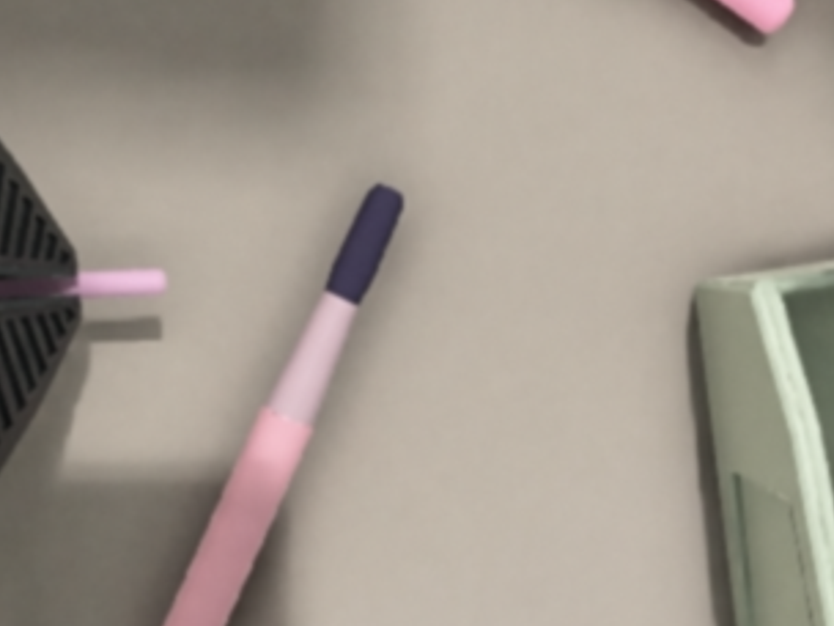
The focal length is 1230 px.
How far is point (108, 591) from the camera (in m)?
0.24
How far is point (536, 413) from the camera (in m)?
0.25
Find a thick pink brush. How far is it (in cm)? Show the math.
Location: (193, 602)
Endpoints: (246, 437), (298, 460)
Apparent span = sqrt((298 - 246)**2 + (460 - 437)**2) = 57 px
True span ~ 1.1 cm
Depth = focal length * true span / apparent span = 1230 * 1.1 / 57 = 23.7 cm
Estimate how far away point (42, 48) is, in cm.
23.1
